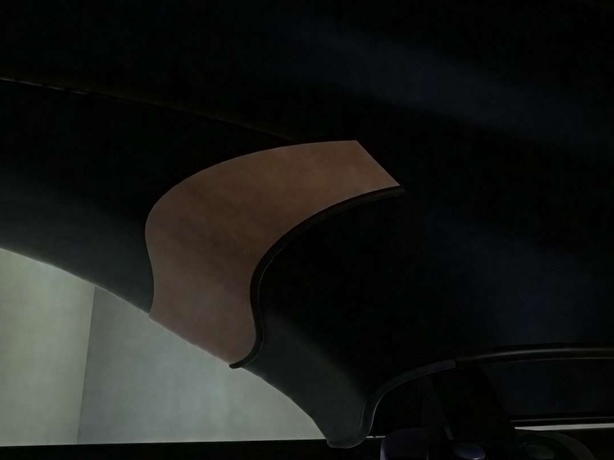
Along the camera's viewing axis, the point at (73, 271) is 16.8 cm out.
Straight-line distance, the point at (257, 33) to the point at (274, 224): 3.2 cm.
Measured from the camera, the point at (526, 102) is 14.0 cm away.
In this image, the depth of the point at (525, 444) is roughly 12.3 cm.
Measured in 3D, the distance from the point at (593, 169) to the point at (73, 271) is 10.8 cm.
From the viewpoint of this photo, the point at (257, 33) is 12.9 cm away.
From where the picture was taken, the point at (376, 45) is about 13.3 cm away.
